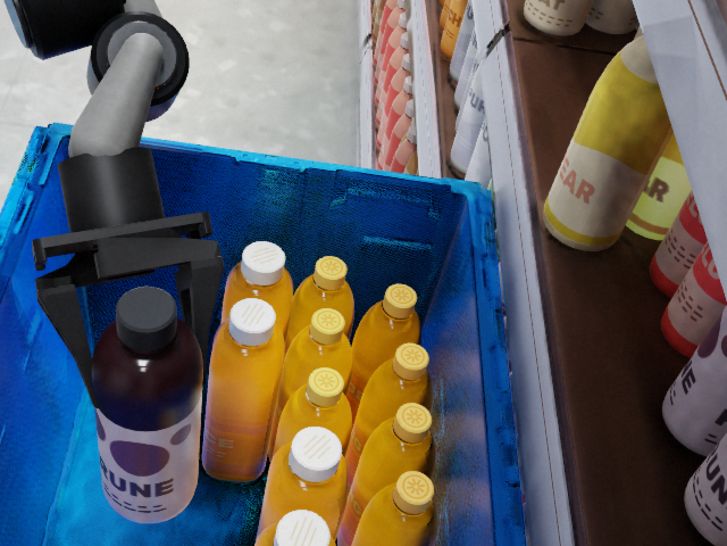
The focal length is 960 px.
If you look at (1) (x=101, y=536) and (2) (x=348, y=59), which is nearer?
(1) (x=101, y=536)

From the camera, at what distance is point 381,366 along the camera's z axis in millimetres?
879

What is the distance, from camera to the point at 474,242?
839mm

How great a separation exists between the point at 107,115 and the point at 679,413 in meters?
0.439

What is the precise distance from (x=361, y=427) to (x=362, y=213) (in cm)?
20.1

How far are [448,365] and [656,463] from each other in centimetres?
22.3

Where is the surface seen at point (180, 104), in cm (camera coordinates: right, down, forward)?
(-39.8, -36.6, 207.2)

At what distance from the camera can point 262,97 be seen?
213.6cm

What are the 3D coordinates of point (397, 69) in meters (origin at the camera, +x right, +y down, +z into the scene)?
(0.063, -0.382, 1.810)

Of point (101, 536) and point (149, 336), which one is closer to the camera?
point (149, 336)

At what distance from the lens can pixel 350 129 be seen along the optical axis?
2.111m

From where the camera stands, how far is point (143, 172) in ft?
1.850

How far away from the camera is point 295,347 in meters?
0.874

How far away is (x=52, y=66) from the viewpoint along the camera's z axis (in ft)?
6.842

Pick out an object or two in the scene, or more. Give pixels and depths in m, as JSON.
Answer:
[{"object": "dark bottle", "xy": [159, 369], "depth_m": 0.532}, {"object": "orange juice bottle", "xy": [232, 419], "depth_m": 0.898}, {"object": "yellow drink bottle", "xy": [609, 132], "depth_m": 0.734}]

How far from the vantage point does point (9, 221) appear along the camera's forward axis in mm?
764

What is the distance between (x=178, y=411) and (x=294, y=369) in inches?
12.77

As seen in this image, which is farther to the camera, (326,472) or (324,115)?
(324,115)
